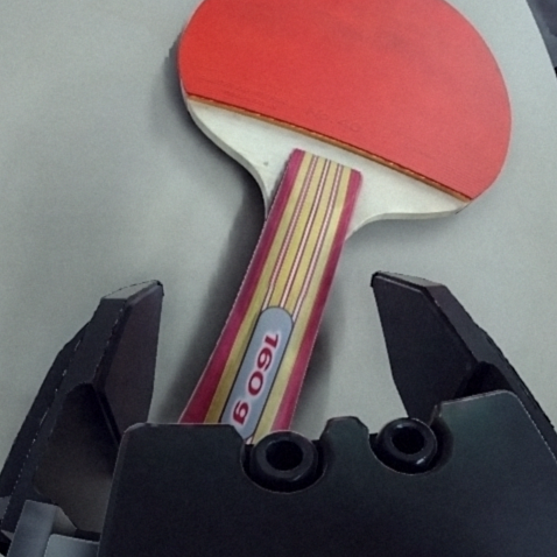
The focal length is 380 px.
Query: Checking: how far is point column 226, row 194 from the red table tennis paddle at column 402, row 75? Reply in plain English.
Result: distance from point column 226, row 194 to the red table tennis paddle at column 402, row 75 is roughly 0.088 m
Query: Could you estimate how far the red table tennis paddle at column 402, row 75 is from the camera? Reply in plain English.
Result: In this image, the depth of the red table tennis paddle at column 402, row 75 is roughly 0.135 m.
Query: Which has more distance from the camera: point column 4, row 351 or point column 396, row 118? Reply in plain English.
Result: Of point column 396, row 118 and point column 4, row 351, the one with the larger depth is point column 396, row 118.
